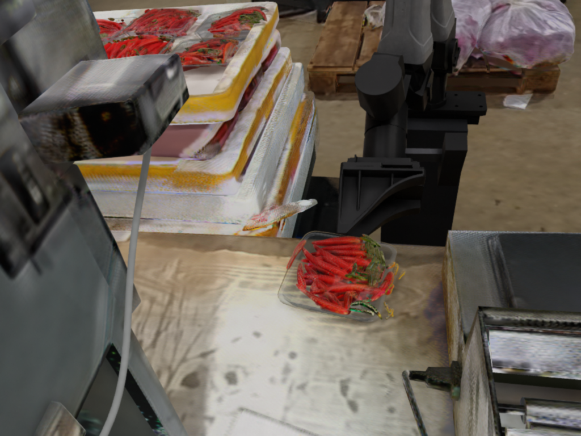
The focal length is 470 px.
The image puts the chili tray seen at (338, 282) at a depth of twenty-one inches.
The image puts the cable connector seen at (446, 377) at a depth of sixteen inches.
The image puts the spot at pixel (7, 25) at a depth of seven inches.
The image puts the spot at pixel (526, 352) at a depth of twelve inches.
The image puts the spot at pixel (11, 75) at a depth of eight inches.
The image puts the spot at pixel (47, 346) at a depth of nine inches.
